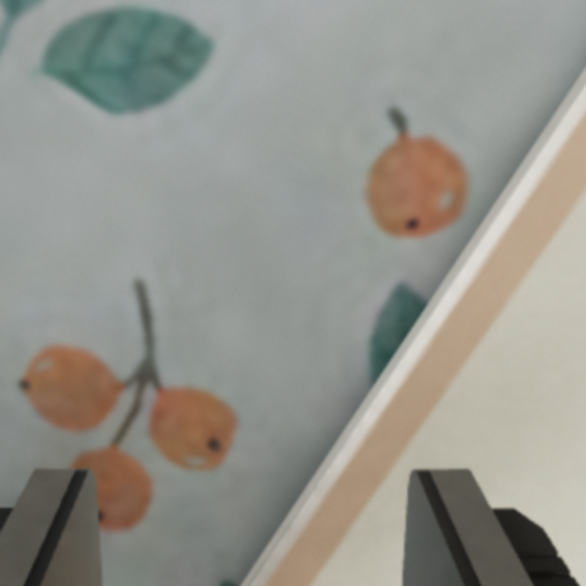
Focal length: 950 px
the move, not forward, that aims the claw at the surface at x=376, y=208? 2.8cm to the right, 2.4cm up
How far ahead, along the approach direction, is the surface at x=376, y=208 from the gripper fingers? Around 11.2cm
